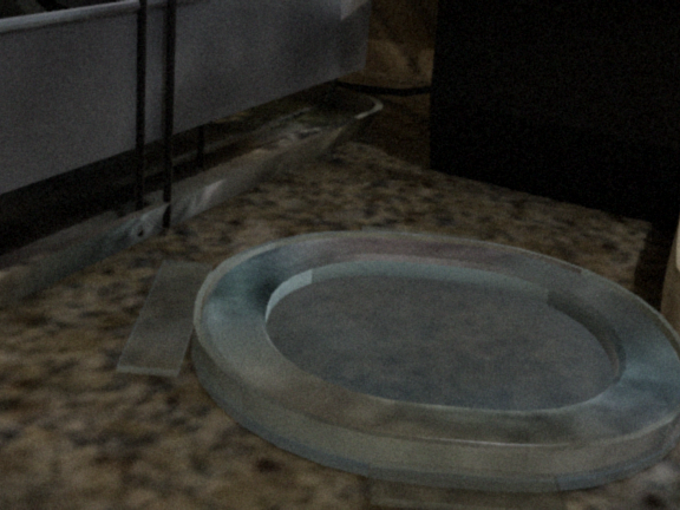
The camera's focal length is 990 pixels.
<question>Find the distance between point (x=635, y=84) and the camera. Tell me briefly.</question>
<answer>From the lens, point (x=635, y=84) is about 441 millimeters away.</answer>
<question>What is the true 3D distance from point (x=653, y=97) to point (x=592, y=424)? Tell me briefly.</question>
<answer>Straight-line distance, point (x=653, y=97) to point (x=592, y=424): 212 millimeters.</answer>
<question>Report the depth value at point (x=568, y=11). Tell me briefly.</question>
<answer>Point (x=568, y=11) lies at roughly 442 millimeters from the camera.</answer>
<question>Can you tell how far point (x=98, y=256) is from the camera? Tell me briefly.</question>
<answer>Seen from the camera, point (x=98, y=256) lies at a depth of 372 millimeters.</answer>
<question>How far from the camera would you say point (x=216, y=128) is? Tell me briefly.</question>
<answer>The distance between the lens and point (x=216, y=128) is 539 millimeters.</answer>
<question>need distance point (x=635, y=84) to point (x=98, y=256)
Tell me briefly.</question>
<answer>A straight line from point (x=635, y=84) to point (x=98, y=256) would be 246 millimeters long.</answer>
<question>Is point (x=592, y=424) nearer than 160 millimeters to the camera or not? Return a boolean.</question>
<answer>false</answer>
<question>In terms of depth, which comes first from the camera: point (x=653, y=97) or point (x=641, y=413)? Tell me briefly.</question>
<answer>In the depth comparison of point (x=653, y=97) and point (x=641, y=413), the closer one is point (x=641, y=413).</answer>
